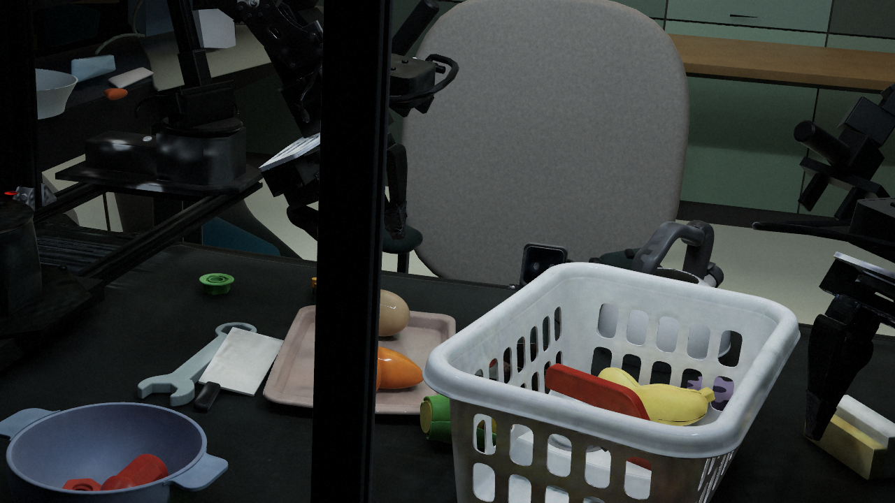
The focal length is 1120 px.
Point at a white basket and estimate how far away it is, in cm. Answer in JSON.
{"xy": [691, 448], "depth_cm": 63.1}
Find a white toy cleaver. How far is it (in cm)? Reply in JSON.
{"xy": [232, 374], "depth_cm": 92.3}
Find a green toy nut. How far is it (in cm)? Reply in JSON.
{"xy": [208, 282], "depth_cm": 111.1}
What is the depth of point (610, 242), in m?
1.781
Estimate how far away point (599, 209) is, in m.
1.774
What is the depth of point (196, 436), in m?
0.733
